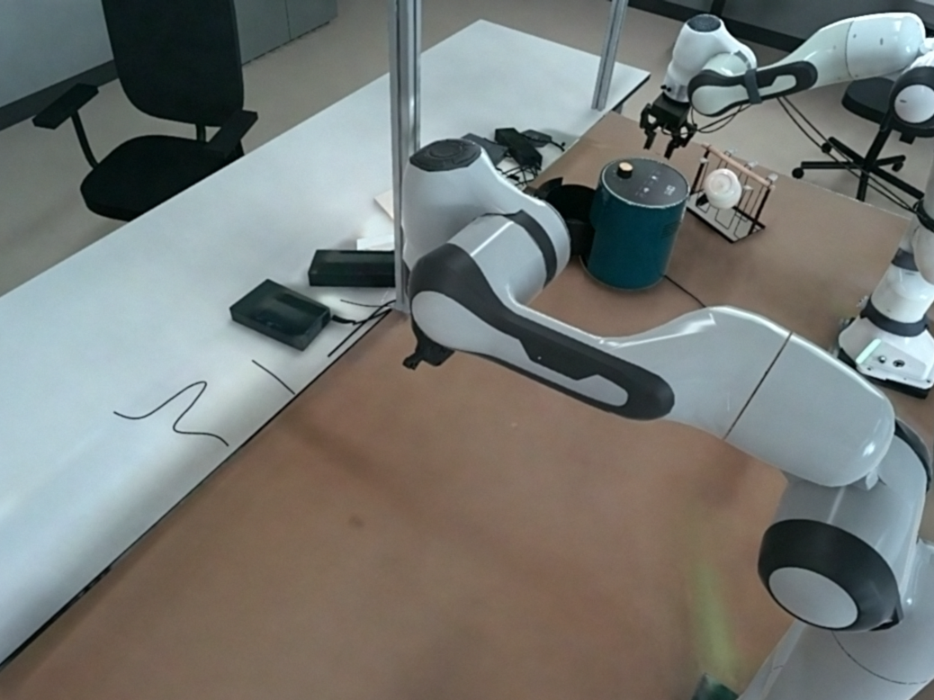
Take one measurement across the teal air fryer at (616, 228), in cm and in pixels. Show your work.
True span ≈ 29.9 cm
Edge pixels: (601, 172), (633, 289)
Apparent span = √((633 − 601)² + (289 − 172)²) = 121 px
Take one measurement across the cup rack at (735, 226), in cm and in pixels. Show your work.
True span ≈ 21.9 cm
Edge pixels: (692, 185), (764, 203)
Apparent span = √((764 − 692)² + (203 − 185)²) = 74 px
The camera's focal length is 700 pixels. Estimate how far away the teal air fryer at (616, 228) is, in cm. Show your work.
Depth = focal length × true span ÷ apparent span = 700 × 29.9 ÷ 121 = 173.0 cm
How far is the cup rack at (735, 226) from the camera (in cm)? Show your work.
Depth = focal length × true span ÷ apparent span = 700 × 21.9 ÷ 74 = 207.2 cm
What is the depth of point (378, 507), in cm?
133.7
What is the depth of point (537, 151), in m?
2.18
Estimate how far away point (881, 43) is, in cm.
126.9
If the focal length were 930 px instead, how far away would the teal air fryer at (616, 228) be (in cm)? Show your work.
Depth = focal length × true span ÷ apparent span = 930 × 29.9 ÷ 121 = 229.8 cm
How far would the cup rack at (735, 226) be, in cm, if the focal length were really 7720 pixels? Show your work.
Depth = focal length × true span ÷ apparent span = 7720 × 21.9 ÷ 74 = 2284.7 cm
